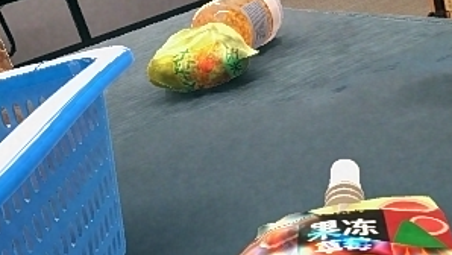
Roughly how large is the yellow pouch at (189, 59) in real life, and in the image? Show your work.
True size: about 9.7 cm
Edge pixels: (147, 69), (248, 46)
Size in the image = sqrt((248 - 147)^2 + (69 - 46)^2) = 104 px
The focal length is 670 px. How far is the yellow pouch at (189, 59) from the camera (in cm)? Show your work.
Distance from the camera = focal length * true size / size in the image = 670 * 9.7 / 104 = 62.5 cm
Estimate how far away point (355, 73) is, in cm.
55.6
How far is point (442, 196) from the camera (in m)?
0.330
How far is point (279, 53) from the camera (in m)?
0.689
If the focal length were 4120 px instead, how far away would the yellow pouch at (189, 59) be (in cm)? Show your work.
Distance from the camera = focal length * true size / size in the image = 4120 * 9.7 / 104 = 384.3 cm
